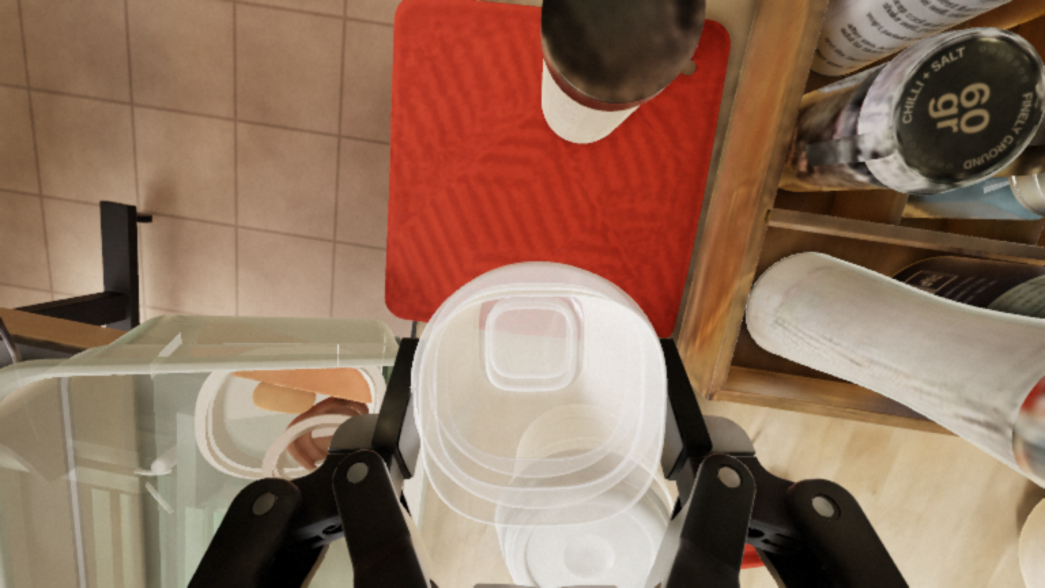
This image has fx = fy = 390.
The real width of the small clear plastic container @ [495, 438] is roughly 65 millimeters.
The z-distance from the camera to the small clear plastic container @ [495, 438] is 136 millimeters.
